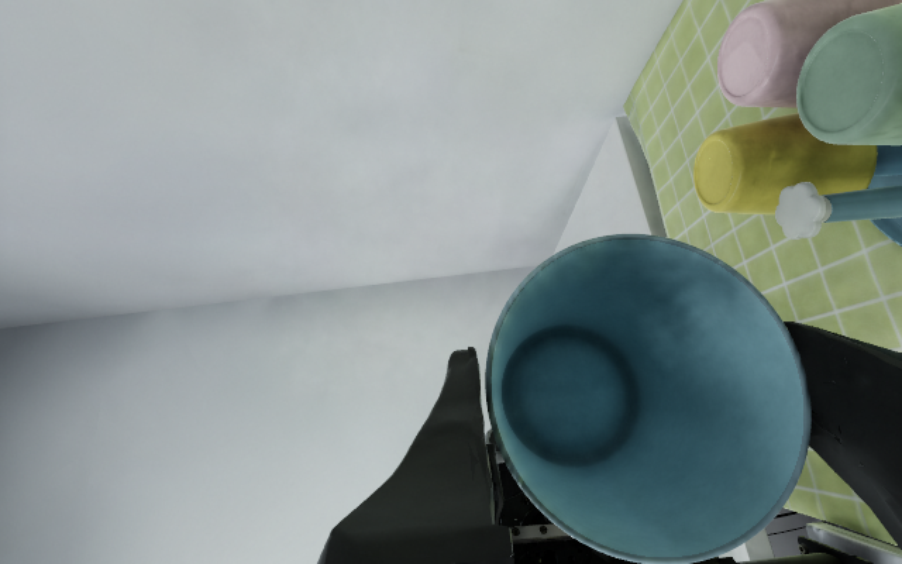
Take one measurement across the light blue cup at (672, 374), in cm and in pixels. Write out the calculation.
Actual size: about 7.6 cm
Edge pixels: (538, 509), (758, 289)
Size in pixels = sqrt((758 - 538)^2 + (509 - 289)^2) = 311 px
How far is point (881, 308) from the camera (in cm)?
36.0
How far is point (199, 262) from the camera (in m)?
1.290
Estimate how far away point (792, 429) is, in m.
0.109
